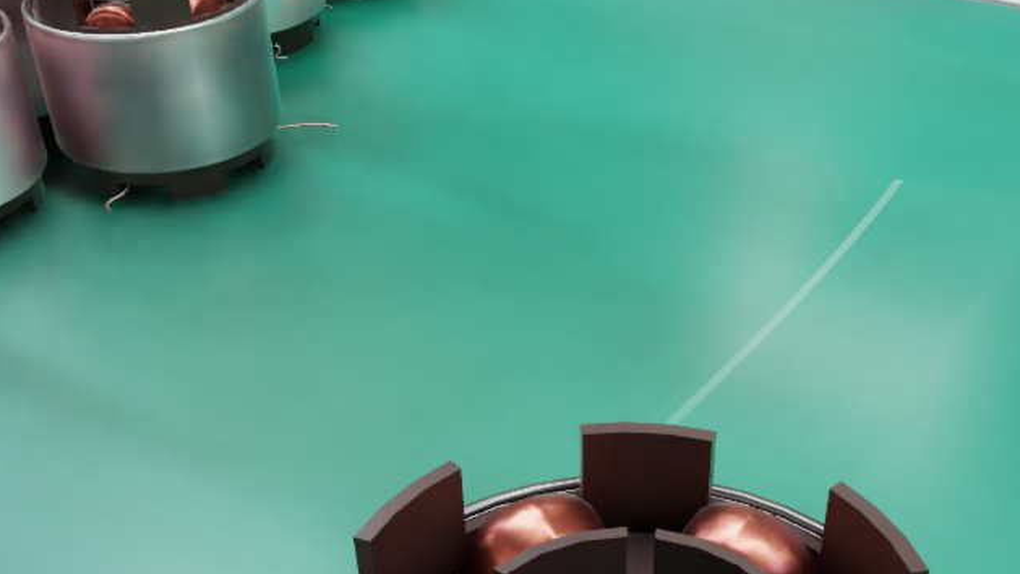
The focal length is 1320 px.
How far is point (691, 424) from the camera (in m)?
0.205
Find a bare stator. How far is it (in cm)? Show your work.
Position in the image: (115, 52)
Edge pixels: (47, 107), (272, 46)
Size in pixels = √((272 - 47)² + (107 - 46)²) = 233 px
Real size ≈ 4.4 cm
Distance from the camera = focal length · real size / size in pixels = 1320 · 4.4 / 233 = 24.9 cm
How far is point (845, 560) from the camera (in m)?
0.097
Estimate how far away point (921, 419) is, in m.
0.206
